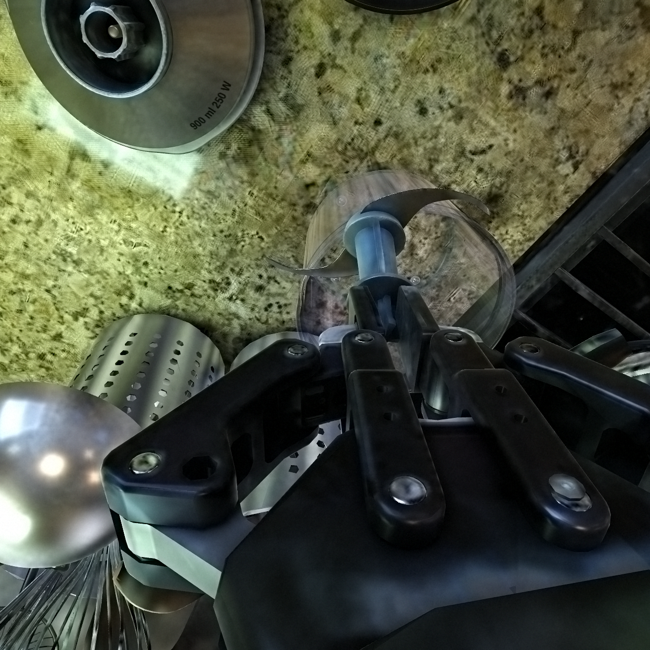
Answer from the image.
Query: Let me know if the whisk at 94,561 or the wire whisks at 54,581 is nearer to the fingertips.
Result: whisk
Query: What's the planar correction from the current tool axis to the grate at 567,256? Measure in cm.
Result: right 18.1, down 4.7
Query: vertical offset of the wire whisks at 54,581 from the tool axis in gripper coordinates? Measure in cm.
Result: down 19.4
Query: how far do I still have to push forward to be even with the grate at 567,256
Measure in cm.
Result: 19.2
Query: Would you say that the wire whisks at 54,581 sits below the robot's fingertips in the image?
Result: yes
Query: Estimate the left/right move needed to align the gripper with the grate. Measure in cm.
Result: right 18.1
